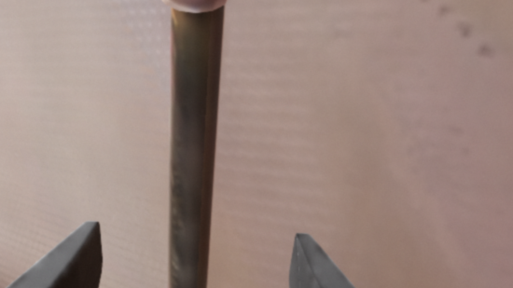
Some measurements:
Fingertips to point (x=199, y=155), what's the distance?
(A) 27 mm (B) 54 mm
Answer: B
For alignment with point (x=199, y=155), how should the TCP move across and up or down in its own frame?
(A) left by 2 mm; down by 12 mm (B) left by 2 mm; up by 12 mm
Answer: A
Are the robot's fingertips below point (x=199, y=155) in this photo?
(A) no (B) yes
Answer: B
